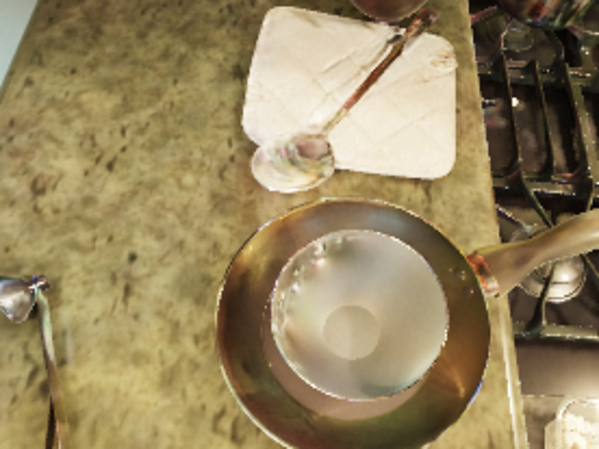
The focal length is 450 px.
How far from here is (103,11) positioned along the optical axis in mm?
525

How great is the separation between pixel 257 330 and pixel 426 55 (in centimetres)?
34.8

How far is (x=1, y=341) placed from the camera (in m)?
0.353

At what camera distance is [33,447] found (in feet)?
1.036

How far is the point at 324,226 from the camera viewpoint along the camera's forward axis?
0.374 m

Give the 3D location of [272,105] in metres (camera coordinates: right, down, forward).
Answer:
(-0.017, -0.110, 0.449)

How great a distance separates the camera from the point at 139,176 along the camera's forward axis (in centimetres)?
42.4

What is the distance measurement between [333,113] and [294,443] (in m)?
0.303

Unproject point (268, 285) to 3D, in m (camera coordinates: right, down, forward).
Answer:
(-0.019, 0.052, 0.361)

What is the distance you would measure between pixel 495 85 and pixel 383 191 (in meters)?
0.433

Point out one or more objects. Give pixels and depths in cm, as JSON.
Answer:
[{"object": "quilted fabric mat", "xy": [294, 87], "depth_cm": 46.1}]

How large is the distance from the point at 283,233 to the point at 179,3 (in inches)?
12.51

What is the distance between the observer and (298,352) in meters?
0.315

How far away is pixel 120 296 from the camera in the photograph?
0.369m

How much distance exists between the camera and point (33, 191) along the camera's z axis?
16.39 inches
